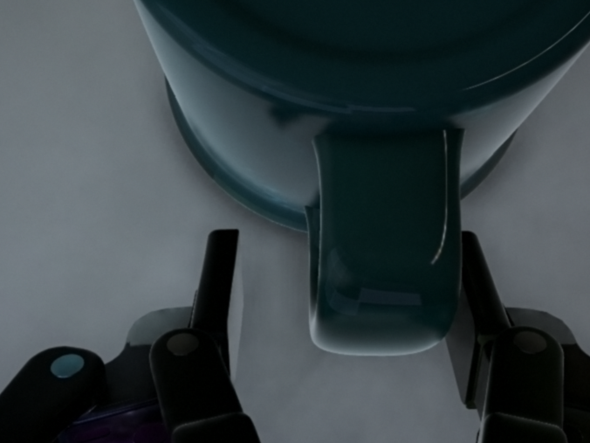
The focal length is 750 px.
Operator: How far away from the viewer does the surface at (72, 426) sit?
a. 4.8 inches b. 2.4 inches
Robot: a. 4.8 inches
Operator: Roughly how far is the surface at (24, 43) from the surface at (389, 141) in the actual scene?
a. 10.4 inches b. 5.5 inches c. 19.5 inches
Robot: b. 5.5 inches
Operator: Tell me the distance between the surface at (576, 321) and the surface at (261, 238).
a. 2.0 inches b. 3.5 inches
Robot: b. 3.5 inches
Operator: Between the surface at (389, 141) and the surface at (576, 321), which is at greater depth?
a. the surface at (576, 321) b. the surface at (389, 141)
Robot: a. the surface at (576, 321)
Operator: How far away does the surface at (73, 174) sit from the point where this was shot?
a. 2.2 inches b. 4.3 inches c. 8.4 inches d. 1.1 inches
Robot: c. 8.4 inches
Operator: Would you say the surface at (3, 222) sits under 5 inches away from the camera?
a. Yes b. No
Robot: b. No
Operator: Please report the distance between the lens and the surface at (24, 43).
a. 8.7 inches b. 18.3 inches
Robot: a. 8.7 inches
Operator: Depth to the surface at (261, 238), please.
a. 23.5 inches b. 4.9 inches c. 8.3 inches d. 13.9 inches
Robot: c. 8.3 inches
